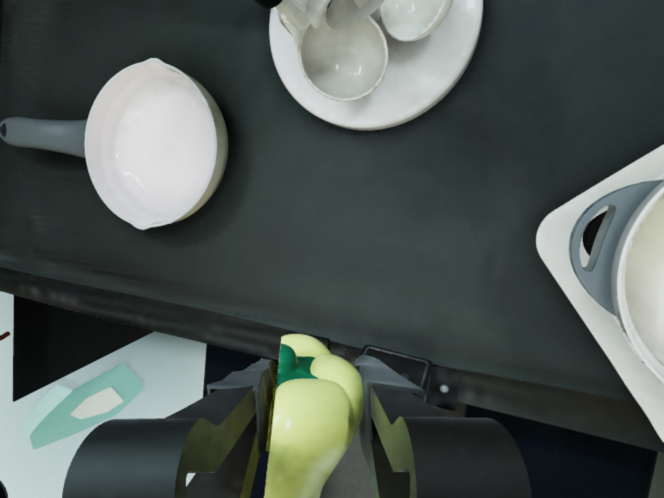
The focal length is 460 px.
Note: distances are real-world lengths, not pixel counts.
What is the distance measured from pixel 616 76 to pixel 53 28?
427 mm

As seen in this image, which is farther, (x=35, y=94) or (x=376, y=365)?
(x=35, y=94)

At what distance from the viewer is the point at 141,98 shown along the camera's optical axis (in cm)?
36.3

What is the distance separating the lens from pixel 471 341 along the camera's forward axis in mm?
308

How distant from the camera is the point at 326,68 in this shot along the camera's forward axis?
28.0cm

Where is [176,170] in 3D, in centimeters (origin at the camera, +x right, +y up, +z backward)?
(-12.2, 6.1, -36.4)

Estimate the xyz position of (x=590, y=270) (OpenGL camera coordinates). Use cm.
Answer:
(11.5, -0.9, -20.6)

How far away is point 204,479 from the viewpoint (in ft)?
0.390

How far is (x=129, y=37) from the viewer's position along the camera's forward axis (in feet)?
1.210

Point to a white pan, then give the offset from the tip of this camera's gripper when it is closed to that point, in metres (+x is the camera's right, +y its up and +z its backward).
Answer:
[166, 173], offset (-0.125, 0.104, -0.210)

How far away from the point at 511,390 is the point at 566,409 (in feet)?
0.112

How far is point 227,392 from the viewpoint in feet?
0.401

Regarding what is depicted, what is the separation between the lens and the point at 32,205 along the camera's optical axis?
1.372 ft

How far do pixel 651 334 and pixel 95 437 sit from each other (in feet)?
0.855

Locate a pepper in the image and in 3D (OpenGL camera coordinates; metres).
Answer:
(327, 422), at (-0.001, -0.044, -0.117)

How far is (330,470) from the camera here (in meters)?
0.129

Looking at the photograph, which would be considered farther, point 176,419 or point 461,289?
point 461,289

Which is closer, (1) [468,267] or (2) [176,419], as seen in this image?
(2) [176,419]

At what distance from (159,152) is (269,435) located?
29.5cm
